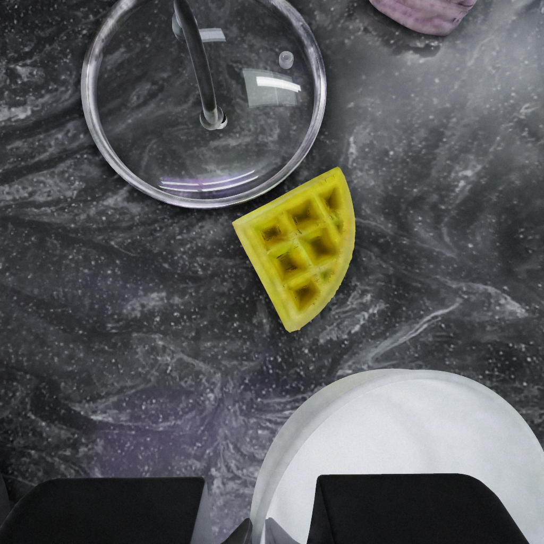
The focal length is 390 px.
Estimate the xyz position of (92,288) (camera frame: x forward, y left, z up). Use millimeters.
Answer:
(278, 127, -12)

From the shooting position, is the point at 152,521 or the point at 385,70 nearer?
the point at 152,521

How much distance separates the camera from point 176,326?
0.28m

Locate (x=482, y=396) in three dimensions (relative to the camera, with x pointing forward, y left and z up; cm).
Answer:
(13.9, -7.5, -4.4)

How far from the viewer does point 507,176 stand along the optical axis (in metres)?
0.29

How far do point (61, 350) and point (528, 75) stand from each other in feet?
1.29

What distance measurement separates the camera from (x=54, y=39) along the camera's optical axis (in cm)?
28.1

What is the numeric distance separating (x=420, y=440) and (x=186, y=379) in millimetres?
161

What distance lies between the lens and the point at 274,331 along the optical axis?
281 millimetres

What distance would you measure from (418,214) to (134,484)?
0.28m

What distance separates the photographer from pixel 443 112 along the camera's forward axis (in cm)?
28.8

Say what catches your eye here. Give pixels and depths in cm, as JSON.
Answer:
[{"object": "clear glass lid", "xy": [188, 91], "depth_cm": 25.2}, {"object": "yellow wedge", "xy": [319, 222], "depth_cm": 24.7}]

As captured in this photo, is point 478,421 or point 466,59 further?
point 466,59

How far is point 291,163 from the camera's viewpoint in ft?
0.89

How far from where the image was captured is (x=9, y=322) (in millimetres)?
276

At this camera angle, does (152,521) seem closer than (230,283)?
Yes

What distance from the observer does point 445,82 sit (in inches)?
11.35

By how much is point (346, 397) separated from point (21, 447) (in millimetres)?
262
